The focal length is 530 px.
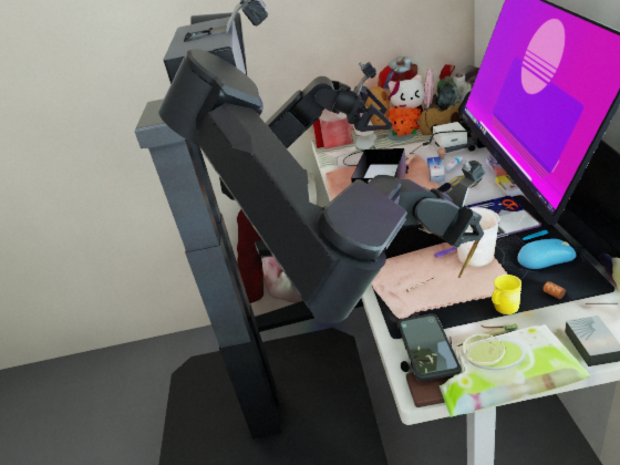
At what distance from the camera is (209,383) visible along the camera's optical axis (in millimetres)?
1655

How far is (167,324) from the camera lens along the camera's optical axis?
2.239 m

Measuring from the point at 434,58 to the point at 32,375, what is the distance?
198.9cm

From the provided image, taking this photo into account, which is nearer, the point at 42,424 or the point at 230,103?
the point at 230,103

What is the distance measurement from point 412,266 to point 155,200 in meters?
1.101

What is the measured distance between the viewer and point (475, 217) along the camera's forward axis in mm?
876

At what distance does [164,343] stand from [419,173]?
1306mm

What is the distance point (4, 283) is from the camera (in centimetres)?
203.7

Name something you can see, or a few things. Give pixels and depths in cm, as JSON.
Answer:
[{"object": "brown wallet", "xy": [424, 395], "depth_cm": 88.0}, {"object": "small grey black box", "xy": [589, 344], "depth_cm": 89.3}, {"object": "green white packet", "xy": [530, 359], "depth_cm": 88.4}, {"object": "smartphone", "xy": [422, 344], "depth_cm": 96.4}, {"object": "white plush toy", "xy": [407, 92], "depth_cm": 171.3}, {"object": "light blue mouse", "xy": [550, 248], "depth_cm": 110.1}]

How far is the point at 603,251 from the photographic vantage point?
106.6 centimetres

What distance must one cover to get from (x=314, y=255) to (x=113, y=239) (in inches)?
63.06

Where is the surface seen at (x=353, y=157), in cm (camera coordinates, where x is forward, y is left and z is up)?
(169.8, -13.8, 23.6)

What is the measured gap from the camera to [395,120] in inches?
68.73

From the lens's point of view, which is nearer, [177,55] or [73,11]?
[177,55]

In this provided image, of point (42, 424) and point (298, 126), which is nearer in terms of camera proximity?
point (298, 126)

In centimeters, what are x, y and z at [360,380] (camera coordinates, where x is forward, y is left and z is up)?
(156.6, -14.8, -43.5)

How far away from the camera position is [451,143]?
5.267 feet

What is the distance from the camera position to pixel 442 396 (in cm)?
87.2
